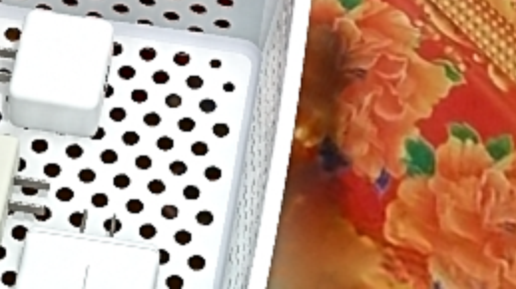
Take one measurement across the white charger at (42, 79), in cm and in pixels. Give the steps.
Actual span ≈ 5.2 cm
Edge pixels: (35, 129), (53, 11)
Apparent span = √((53 − 35)² + (129 − 11)²) = 119 px
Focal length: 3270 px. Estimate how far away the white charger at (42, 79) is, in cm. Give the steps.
Depth = focal length × actual span ÷ apparent span = 3270 × 5.2 ÷ 119 = 142.9 cm
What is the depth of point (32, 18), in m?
1.43
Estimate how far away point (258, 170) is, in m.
1.36
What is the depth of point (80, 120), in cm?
141.9
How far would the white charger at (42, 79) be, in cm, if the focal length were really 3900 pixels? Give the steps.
Depth = focal length × actual span ÷ apparent span = 3900 × 5.2 ÷ 119 = 170.4 cm
